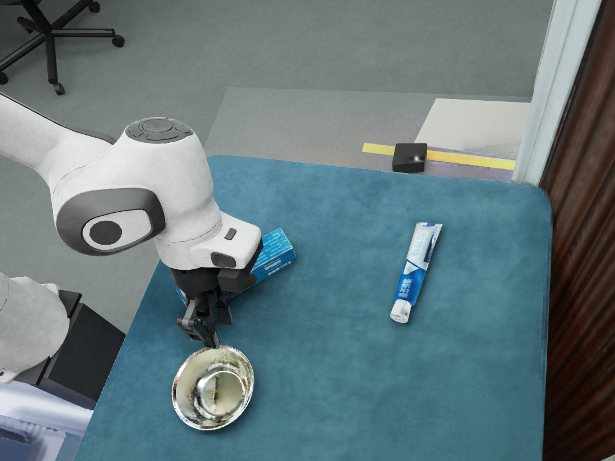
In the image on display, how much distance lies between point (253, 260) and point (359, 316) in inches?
9.79

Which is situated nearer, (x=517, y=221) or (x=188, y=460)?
(x=188, y=460)

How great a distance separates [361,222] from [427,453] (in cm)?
40.1

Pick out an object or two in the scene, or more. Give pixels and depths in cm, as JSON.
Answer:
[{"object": "silver metal bowl", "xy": [211, 404], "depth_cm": 82.5}, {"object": "black block", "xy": [404, 155], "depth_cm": 185.7}]

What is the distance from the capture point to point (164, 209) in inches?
23.67

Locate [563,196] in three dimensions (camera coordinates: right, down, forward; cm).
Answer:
(41.1, -5.5, 83.8)

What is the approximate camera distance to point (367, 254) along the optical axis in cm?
91.4

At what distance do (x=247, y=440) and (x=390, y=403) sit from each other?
0.22 meters

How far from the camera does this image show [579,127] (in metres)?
0.74

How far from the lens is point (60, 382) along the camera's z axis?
94.0 centimetres

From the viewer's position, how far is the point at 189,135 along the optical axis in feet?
1.95

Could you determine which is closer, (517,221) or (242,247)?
(242,247)

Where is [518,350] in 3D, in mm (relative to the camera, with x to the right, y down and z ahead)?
(316, 180, 780)

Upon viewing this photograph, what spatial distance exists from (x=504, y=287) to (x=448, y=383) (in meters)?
0.18

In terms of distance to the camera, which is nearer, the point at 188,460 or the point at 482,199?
the point at 188,460

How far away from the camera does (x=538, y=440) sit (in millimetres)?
712

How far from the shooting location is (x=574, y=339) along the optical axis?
2.894ft

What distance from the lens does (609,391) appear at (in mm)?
776
